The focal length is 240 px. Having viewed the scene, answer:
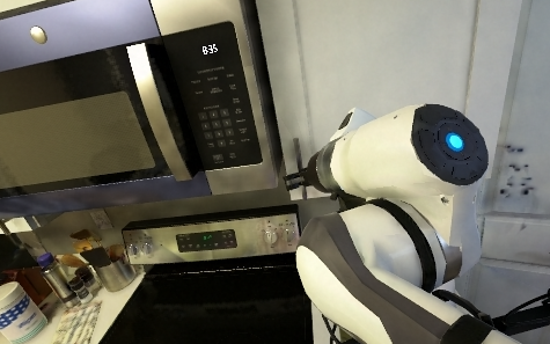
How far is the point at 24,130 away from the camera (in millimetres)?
509

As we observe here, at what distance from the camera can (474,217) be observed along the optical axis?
214mm

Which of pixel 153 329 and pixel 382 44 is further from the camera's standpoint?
pixel 153 329

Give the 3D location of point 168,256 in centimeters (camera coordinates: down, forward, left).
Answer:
(34.1, 100.5, 43.4)

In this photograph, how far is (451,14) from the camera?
42.2cm

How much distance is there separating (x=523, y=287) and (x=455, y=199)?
124.2cm

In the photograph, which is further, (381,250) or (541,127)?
(541,127)

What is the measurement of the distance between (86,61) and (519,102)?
1.13m

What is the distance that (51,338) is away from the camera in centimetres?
94.2

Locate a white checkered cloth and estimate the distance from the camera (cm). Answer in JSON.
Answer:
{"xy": [73, 339], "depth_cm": 91.8}

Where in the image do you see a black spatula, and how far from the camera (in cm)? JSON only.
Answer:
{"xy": [99, 260], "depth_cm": 97.3}

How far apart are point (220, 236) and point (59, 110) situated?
25.24 inches

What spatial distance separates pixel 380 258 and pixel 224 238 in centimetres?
83.3

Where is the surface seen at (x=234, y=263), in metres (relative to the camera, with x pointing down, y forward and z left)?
(0.392, 1.068, 0.175)

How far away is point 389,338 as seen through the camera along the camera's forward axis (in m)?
0.15

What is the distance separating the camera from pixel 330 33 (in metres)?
0.45

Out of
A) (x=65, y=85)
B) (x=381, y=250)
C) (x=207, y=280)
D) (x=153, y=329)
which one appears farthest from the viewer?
(x=207, y=280)

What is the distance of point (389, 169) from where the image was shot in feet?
0.69

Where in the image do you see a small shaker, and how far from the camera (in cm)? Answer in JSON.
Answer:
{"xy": [78, 285], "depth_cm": 102.4}

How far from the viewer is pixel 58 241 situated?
1.21m
